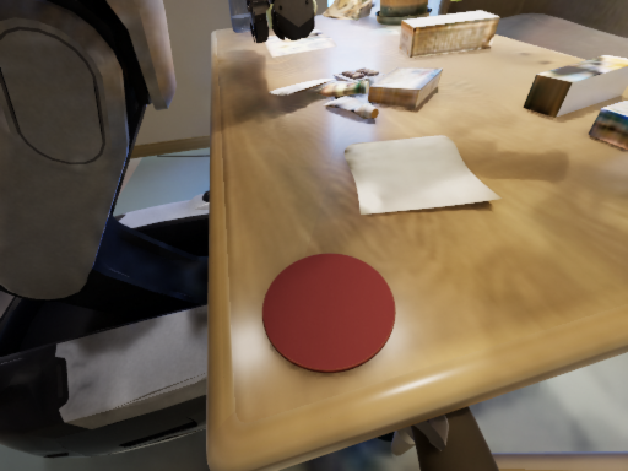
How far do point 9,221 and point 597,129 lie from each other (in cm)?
78.2

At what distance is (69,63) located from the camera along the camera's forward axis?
1.081 feet

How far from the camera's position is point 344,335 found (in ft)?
0.58

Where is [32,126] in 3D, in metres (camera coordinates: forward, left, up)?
(0.361, 0.352, 0.136)

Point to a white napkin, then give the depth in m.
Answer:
[372, 167], 0.304 m

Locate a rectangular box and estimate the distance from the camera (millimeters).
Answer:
(546, 96), 354 millimeters

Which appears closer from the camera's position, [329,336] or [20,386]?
[329,336]

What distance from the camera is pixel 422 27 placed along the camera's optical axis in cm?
54.0

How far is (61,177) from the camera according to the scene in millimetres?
412

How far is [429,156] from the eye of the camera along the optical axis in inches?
11.98

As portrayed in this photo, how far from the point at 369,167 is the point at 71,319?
0.87 metres

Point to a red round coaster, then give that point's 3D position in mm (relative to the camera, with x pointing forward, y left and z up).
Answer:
[344, 315], at (187, -19, -52)

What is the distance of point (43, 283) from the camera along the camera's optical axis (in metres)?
0.53

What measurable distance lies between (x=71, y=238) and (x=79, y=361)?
9.41 inches

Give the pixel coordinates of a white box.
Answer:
(481, 37)

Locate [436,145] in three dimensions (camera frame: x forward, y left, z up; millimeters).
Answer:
(315, -133, 98)

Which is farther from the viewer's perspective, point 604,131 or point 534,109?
point 534,109

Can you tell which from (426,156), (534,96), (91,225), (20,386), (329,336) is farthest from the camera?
(20,386)

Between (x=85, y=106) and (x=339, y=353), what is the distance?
1.393ft

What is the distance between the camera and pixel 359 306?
19.1 centimetres

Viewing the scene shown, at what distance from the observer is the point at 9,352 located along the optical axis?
2.207 feet
